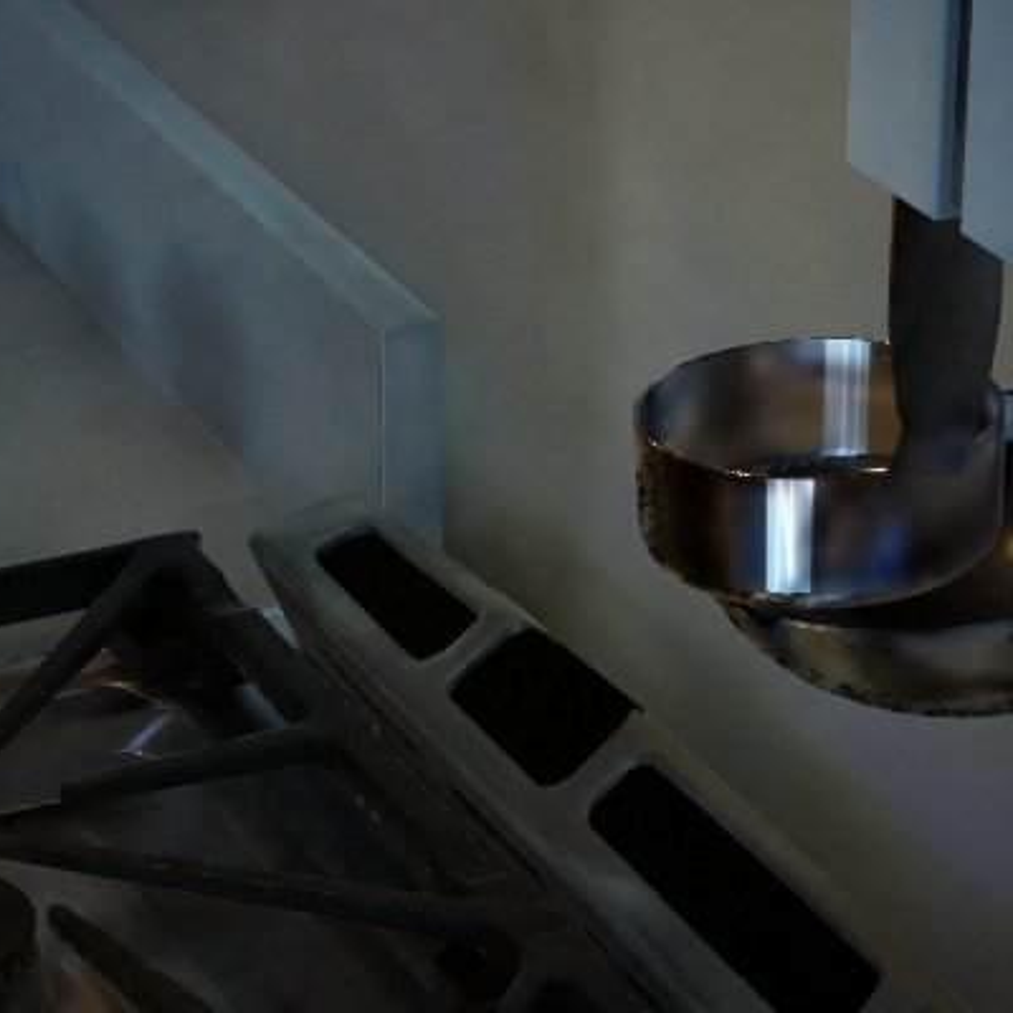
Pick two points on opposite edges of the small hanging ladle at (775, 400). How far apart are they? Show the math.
True size ≈ 5.1 cm
Edge pixels: (636, 400), (1005, 400)
Size in the image = 1005 − 636 = 369 px
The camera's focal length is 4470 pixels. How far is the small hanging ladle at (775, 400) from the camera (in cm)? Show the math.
Depth = focal length × true size ÷ size in the image = 4470 × 5.1 ÷ 369 = 61.8 cm
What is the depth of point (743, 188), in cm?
123.8
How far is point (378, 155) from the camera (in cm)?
148.0
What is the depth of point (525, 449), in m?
1.412
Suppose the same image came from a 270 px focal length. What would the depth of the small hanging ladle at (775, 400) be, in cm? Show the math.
Depth = focal length × true size ÷ size in the image = 270 × 5.1 ÷ 369 = 3.7 cm
